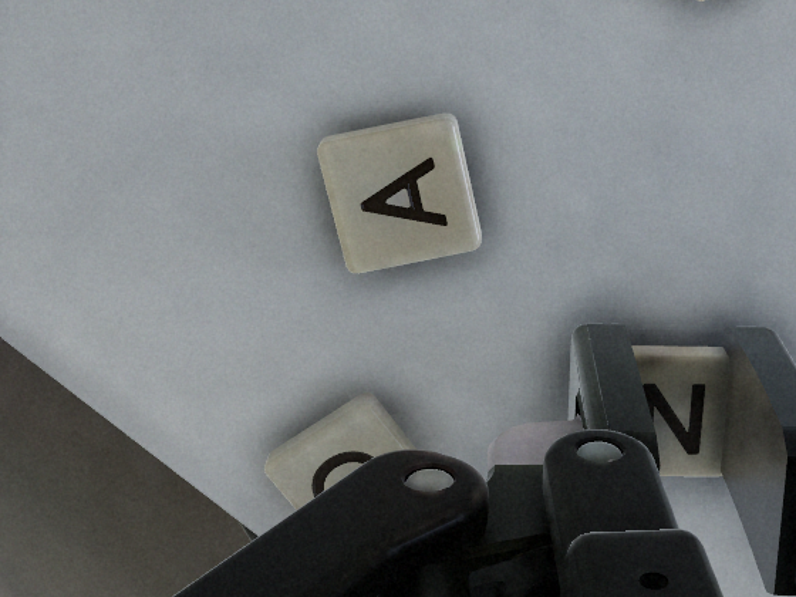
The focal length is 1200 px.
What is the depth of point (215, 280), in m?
0.170
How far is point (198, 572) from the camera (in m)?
0.271
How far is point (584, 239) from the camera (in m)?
0.171
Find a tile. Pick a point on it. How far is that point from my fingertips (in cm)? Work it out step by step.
Where the fingertips would meet: pixel (666, 390), depth ≈ 17.4 cm
Tile: pixel (377, 194), depth ≈ 16.2 cm
Ahead = object depth - fingertip depth = 16.2 - 17.4 = -1.2 cm
Right of the fingertips ≈ -4.0 cm
Down from the fingertips ≈ -2.8 cm
Straight-line distance = sqrt(ahead^2 + right^2 + down^2) = sqrt((-1.2)^2 + (-4.0)^2 + (-2.8)^2) = 5.0 cm
